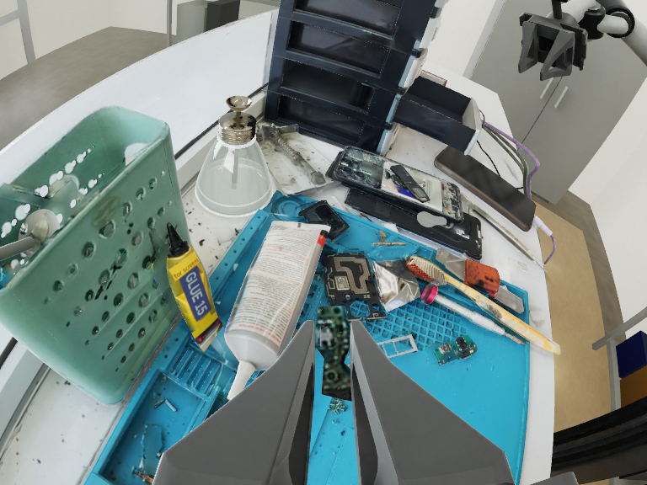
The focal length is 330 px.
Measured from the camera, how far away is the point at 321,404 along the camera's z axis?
0.22 metres

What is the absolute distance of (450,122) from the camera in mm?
356

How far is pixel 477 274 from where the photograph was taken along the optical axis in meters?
0.31

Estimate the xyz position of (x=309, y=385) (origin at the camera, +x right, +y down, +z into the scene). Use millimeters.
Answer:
(-4, 46, 100)

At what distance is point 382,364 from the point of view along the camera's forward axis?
7.8 cm

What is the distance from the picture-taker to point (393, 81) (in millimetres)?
339

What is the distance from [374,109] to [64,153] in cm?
32.8

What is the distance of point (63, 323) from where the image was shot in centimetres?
11.9

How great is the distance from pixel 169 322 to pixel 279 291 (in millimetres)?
90

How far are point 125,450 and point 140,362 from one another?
2.55 inches

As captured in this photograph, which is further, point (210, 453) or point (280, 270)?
point (280, 270)

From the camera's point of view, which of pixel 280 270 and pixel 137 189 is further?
pixel 280 270

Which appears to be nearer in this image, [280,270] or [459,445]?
[459,445]

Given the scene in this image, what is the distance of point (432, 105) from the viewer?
0.45 meters

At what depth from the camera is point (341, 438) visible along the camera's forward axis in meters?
0.20

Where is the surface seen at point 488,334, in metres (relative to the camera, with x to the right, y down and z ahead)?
(0.157, 0.088, 0.281)

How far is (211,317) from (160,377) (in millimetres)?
59
